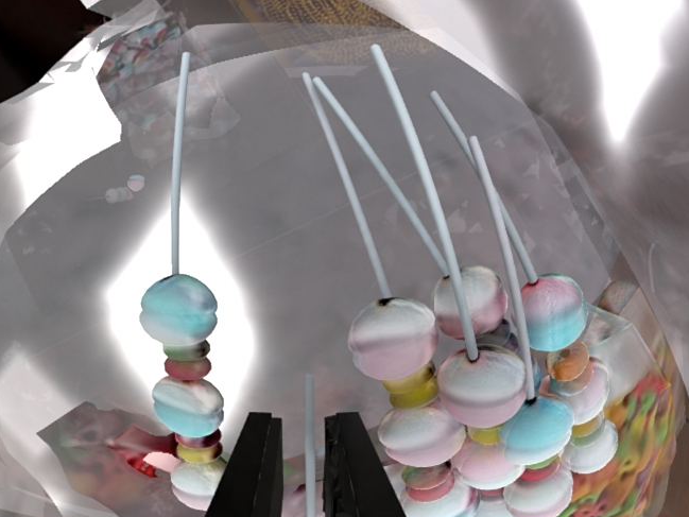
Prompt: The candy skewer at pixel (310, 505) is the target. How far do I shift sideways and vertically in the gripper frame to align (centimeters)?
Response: right 0.3 / down 3.5

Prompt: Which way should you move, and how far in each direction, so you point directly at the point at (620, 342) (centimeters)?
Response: right 17.6 / up 0.8

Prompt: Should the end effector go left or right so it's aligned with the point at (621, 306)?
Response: right

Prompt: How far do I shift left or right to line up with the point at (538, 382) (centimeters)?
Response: right 8.2

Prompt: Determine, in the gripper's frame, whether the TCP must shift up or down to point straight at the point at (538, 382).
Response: up

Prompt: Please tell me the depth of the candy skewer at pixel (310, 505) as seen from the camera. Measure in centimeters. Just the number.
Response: 10.5

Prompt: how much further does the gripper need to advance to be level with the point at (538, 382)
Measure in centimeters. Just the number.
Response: 0.7

